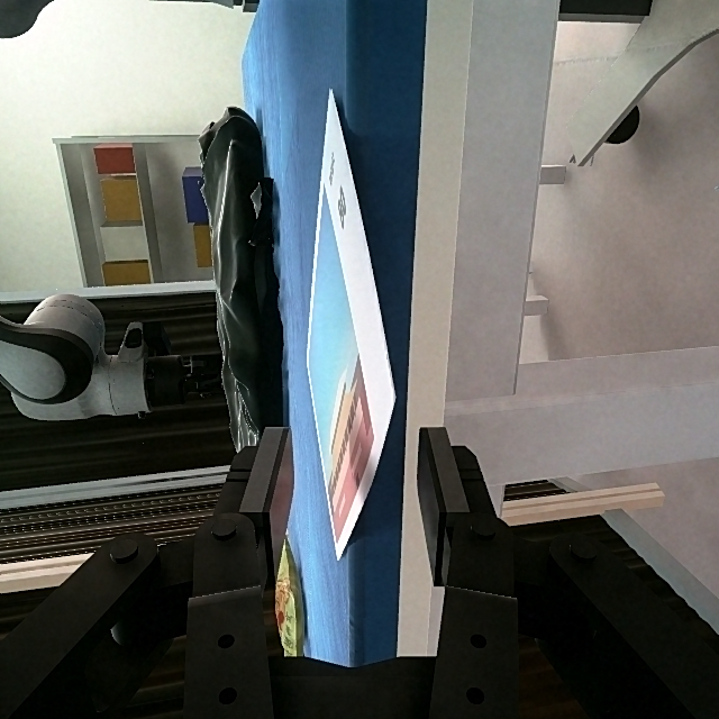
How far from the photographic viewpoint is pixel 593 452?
25.2 cm

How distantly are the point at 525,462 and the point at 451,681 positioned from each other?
17.3 cm

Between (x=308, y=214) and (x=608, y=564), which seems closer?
(x=608, y=564)

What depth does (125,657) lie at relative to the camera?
0.113 meters

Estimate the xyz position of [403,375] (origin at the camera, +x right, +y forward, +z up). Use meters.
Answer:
(0.013, 0.174, -0.005)

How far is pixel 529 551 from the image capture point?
0.391 ft

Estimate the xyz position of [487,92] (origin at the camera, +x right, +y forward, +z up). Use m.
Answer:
(0.043, 0.193, 0.089)

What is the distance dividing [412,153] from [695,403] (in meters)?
0.186

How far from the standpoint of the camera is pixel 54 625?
0.097 metres

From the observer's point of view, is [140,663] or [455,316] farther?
[455,316]

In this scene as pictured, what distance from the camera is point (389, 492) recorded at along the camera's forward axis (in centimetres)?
19.1

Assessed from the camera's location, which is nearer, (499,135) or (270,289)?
(499,135)

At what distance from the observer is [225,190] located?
0.512 metres

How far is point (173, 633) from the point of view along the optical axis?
0.116 m

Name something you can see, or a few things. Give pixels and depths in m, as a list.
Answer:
- picture card (338, 389): 0.182 m
- black backpack (251, 412): 0.502 m

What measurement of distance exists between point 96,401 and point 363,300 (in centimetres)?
77.2

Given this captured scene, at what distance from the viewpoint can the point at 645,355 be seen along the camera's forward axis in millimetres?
281

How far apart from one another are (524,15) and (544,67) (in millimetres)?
18
